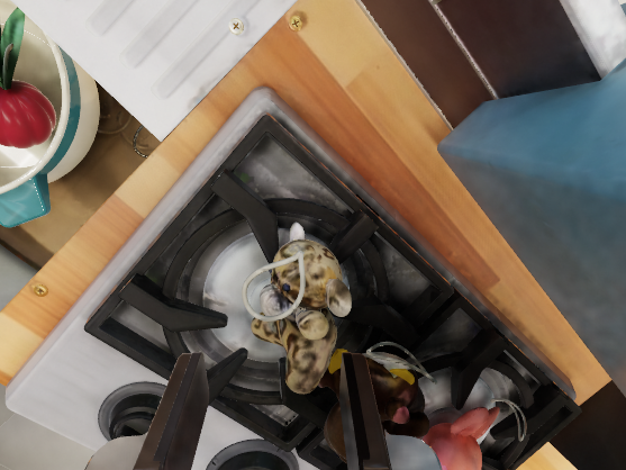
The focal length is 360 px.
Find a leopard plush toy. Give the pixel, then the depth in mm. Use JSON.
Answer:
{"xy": [313, 339], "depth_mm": 142}

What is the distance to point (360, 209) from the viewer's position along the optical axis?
17.5cm

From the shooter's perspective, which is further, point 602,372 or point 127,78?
point 602,372

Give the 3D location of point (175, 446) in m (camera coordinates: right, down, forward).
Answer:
(-0.034, 0.052, 0.087)

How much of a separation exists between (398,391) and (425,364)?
0.186 ft

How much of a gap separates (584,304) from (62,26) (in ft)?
0.800

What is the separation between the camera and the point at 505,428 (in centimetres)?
22.8

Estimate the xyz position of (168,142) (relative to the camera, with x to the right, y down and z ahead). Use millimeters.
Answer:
(-73, -46, 175)

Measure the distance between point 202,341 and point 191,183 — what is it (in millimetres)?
86

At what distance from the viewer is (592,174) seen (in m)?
0.074

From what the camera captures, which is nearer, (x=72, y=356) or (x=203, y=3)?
(x=203, y=3)

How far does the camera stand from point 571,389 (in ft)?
0.840

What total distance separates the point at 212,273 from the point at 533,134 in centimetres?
14.6

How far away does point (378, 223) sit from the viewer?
178 mm

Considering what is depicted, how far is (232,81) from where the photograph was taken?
173 mm

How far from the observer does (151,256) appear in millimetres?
165

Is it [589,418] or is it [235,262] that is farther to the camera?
[589,418]

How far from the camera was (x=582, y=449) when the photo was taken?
26.3 cm
